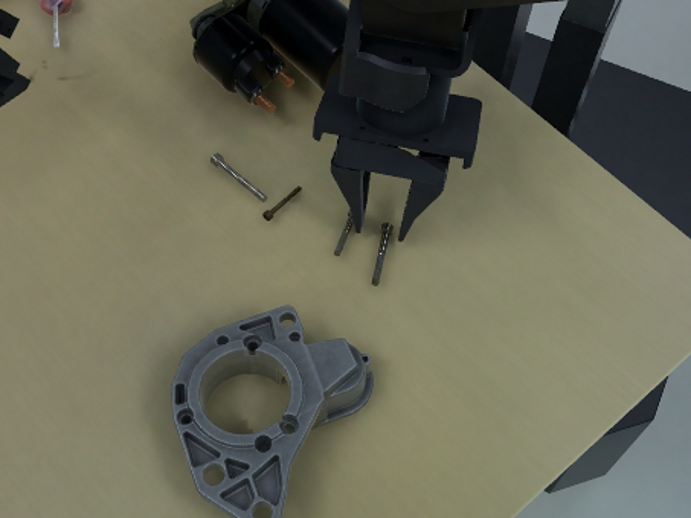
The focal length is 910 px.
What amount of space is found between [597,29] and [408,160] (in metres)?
0.474

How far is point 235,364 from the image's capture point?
576 mm

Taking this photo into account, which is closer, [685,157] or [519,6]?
[519,6]

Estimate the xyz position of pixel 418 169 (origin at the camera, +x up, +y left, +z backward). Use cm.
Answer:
(5.6, -4.6, -56.9)

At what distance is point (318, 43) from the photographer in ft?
2.228

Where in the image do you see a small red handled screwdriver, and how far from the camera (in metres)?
(52, 6), 0.746 metres

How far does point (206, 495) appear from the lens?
0.513m

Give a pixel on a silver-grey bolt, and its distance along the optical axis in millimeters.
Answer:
(218, 162), 676 millimeters

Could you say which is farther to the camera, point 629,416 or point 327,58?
point 629,416

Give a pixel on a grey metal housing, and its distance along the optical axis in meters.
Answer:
(261, 466), 0.524 meters

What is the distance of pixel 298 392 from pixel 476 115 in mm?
211

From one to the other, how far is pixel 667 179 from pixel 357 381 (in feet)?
2.872

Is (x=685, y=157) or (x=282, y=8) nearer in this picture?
(x=282, y=8)

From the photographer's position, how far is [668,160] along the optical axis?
130.9cm

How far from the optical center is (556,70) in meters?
1.013

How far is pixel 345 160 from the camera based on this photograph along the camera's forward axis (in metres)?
0.572

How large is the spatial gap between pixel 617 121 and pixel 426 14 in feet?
3.024

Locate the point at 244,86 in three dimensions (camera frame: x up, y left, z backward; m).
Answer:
(0.130, 0.076, -0.683)

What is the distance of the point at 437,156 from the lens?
0.586m

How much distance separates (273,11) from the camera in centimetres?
69.6
